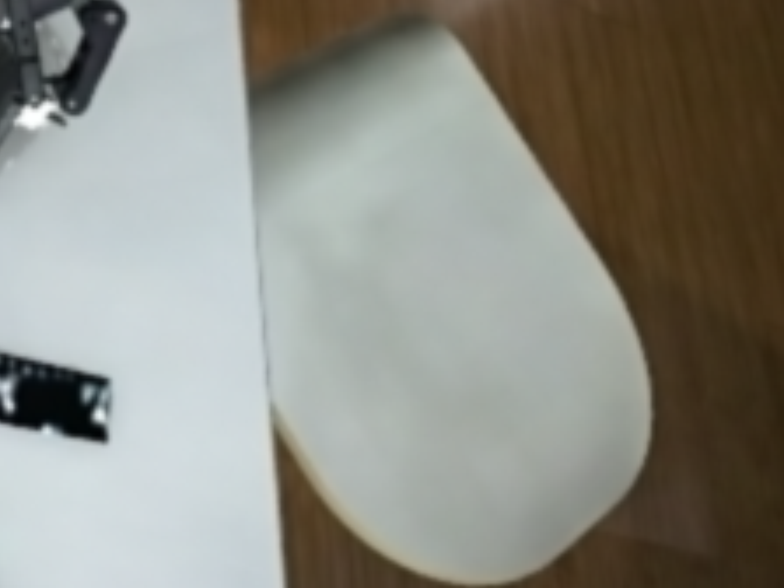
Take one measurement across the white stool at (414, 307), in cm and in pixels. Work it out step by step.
Actual span ≈ 39.2 cm
Edge pixels: (266, 70), (566, 548)
Apparent span = sqrt((566 - 266)^2 + (548 - 70)^2) = 564 px
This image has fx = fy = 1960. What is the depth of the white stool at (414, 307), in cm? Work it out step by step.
Distance = focal length * actual span / apparent span = 1960 * 39.2 / 564 = 136.2 cm
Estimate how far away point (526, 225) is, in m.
1.477
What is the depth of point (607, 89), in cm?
252.6
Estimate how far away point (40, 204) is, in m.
1.003
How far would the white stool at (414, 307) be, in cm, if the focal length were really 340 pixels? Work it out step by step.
Distance = focal length * actual span / apparent span = 340 * 39.2 / 564 = 23.6 cm
